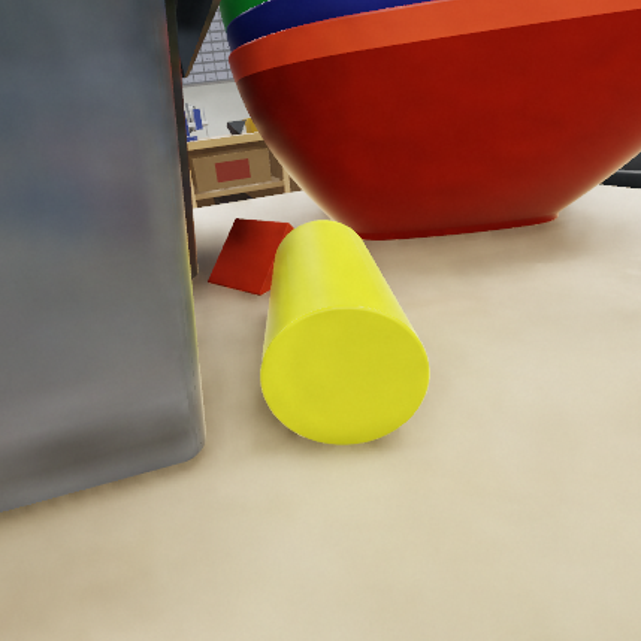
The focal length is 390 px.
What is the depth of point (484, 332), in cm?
10.5
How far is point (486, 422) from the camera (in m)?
0.076
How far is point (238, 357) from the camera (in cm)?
10.9
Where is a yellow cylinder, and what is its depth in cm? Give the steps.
Pixel: (333, 335)
Edge pixels: (260, 378), (395, 300)
Span in pixels = sqrt((395 - 260)^2 + (378 - 300)^2) = 156 px
Real span ≈ 2.8 cm
Depth = focal length * real span / span in pixels = 390 * 2.8 / 156 = 7.0 cm
